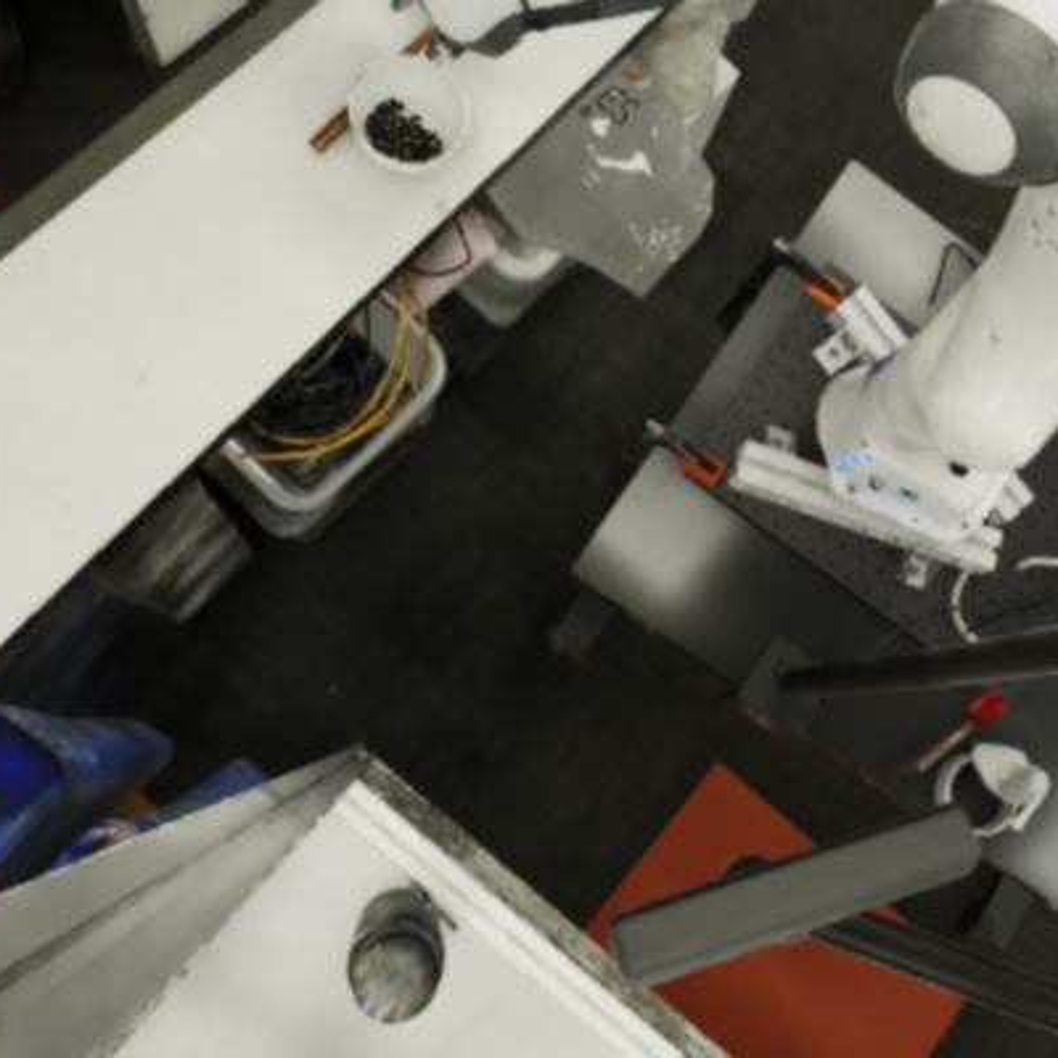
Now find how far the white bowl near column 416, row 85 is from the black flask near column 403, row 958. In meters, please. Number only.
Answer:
0.84
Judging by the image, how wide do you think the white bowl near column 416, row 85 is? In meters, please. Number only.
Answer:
0.11
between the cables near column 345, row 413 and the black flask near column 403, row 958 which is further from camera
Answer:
cables
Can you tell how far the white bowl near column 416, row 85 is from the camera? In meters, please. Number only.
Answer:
1.20
